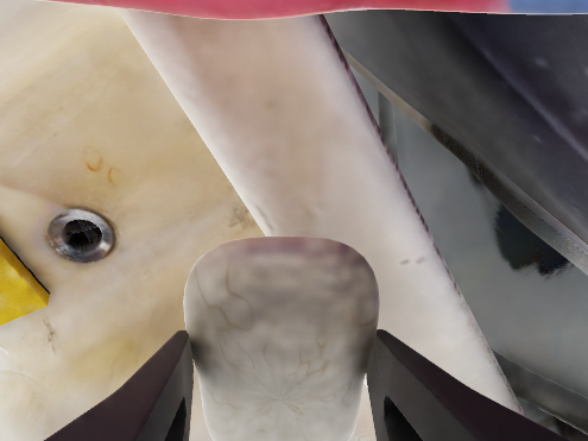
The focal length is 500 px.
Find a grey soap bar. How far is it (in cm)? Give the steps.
Pixel: (261, 351)
Edge pixels: (191, 349), (371, 349)
Apparent size = 371 - 191 = 180 px
Actual size ~ 3.9 cm
Depth = focal length * actual size / apparent size = 500 * 3.9 / 180 = 10.8 cm
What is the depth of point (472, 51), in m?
0.137
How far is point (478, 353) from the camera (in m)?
0.176
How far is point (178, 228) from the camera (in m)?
0.488
